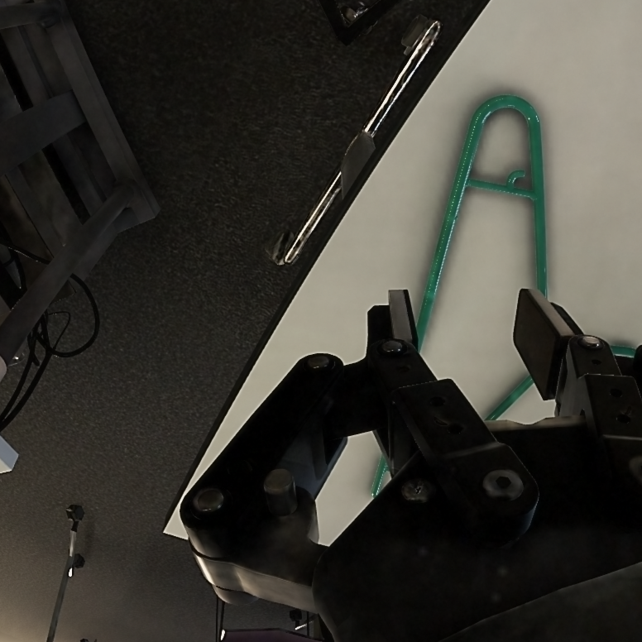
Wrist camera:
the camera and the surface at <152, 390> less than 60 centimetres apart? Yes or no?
no
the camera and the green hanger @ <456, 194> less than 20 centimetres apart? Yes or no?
no
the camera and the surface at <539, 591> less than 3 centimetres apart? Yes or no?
no
